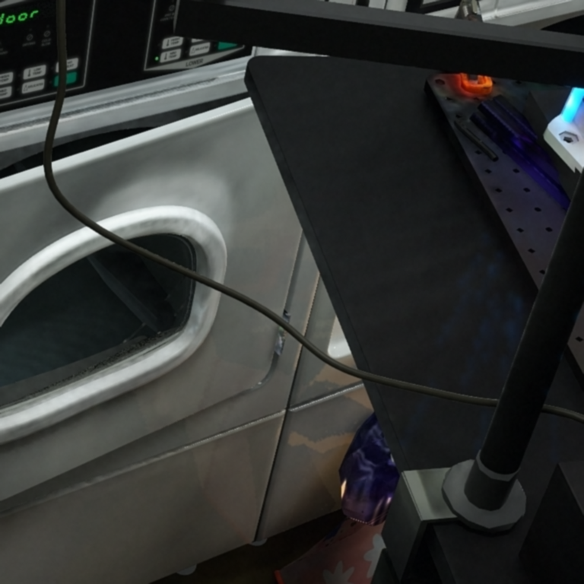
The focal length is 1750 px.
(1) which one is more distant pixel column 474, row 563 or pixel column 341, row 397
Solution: pixel column 341, row 397
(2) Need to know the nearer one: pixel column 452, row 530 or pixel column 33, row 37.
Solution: pixel column 452, row 530
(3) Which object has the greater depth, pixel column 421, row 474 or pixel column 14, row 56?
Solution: pixel column 14, row 56
